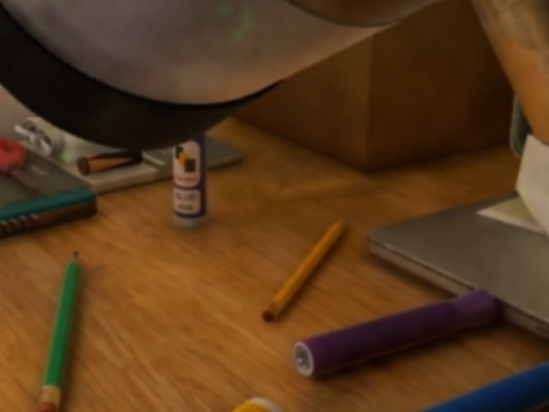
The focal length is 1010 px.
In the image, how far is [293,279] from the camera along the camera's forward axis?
57.4cm

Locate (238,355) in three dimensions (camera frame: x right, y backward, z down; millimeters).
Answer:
(-18, -506, 75)

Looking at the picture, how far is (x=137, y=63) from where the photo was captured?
0.238 m

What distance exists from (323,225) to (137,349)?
20.3 cm

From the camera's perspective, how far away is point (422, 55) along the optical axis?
30.12 inches

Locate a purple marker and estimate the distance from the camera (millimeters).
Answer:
(348, 342), 489 millimeters

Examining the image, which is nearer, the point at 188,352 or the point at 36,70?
the point at 36,70

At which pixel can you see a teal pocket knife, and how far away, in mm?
[56,204], 658 mm

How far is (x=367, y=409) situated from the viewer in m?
0.462

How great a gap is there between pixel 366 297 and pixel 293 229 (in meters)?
0.108

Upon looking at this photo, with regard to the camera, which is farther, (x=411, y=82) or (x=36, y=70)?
(x=411, y=82)

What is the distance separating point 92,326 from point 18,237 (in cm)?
13.9

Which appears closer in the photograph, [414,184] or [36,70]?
[36,70]

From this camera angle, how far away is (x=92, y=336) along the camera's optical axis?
1.708 feet

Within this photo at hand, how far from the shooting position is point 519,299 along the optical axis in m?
0.536

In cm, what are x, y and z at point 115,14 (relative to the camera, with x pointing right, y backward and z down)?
(-3.6, -22.6, -4.3)

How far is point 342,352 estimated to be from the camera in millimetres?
486

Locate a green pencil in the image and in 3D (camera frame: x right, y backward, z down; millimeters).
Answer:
(55,356), at (-105, -480, 73)

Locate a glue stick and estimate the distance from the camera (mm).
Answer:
(184, 199), 656 mm

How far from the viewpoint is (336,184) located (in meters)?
0.751

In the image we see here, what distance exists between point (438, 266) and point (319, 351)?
125 millimetres
